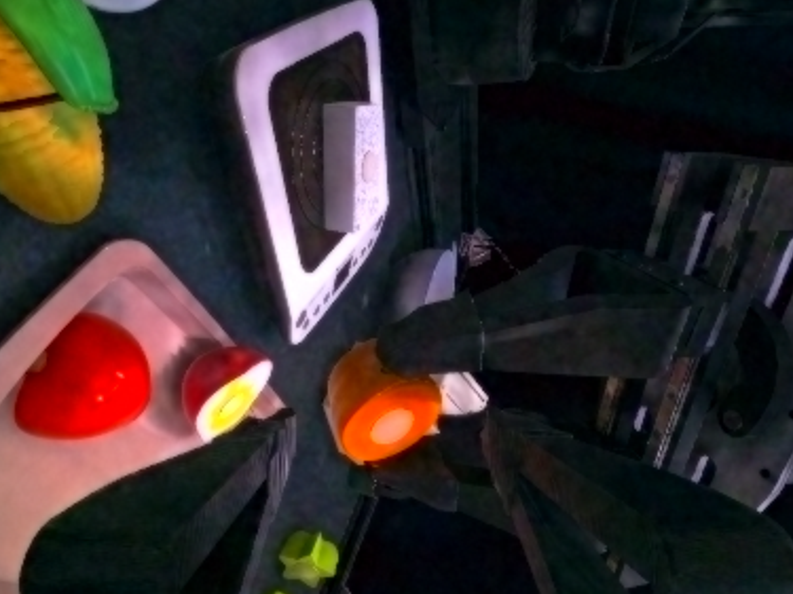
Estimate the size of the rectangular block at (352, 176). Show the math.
True span: about 7.3 cm
Opposite edges: (352, 101), (352, 234)
Apparent span = 234 - 101 = 133 px
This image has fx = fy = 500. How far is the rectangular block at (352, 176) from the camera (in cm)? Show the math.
Distance from the camera = focal length * true span / apparent span = 500 * 7.3 / 133 = 27.4 cm
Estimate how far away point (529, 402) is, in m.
0.678
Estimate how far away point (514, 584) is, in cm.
55.5
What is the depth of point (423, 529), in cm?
60.4
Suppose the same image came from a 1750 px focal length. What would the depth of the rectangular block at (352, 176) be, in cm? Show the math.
Distance from the camera = focal length * true span / apparent span = 1750 * 7.3 / 133 = 96.1 cm
